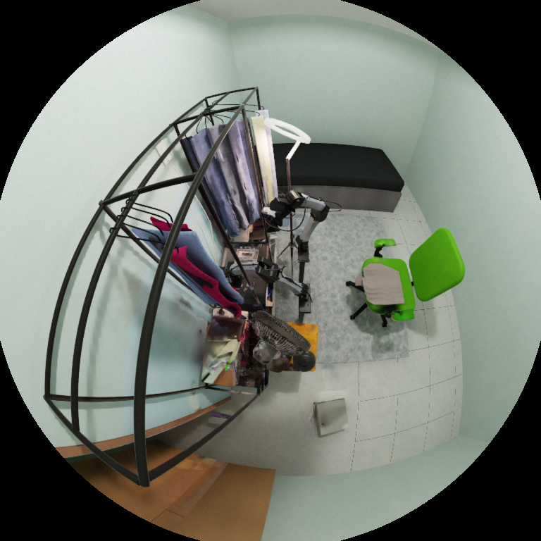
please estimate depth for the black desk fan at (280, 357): The depth is 120.8 cm.
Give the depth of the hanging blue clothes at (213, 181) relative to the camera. The depth is 98.2 cm.
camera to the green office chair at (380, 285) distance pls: 142.2 cm.
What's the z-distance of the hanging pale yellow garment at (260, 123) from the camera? About 76.5 cm from the camera.
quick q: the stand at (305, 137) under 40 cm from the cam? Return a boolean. False
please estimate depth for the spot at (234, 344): The spot at (234, 344) sits about 98.1 cm away.
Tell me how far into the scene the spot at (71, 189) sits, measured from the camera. It's roughly 29.1 cm from the lens.
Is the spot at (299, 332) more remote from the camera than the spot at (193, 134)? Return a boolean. True
